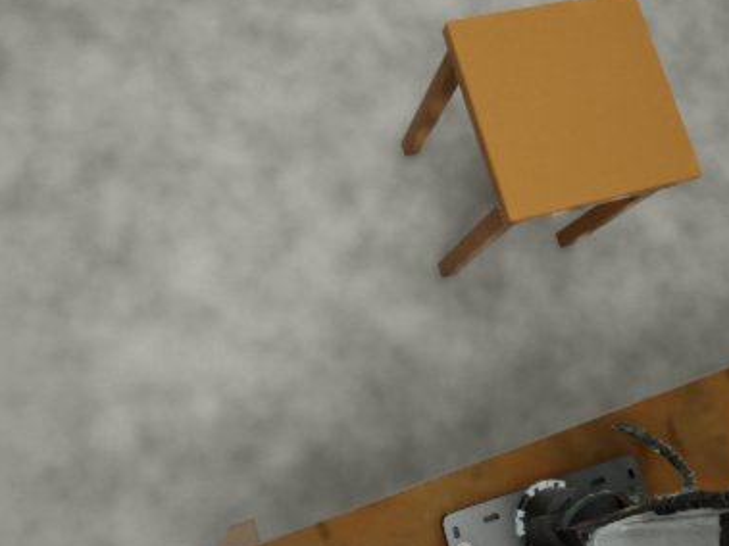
estimated 3D distance, the wooden stool at 574,131 to the point at 170,475	0.89 meters
the wooden stool at 574,131 camera depth	1.13 meters
depth of the point at 581,222	1.44 meters
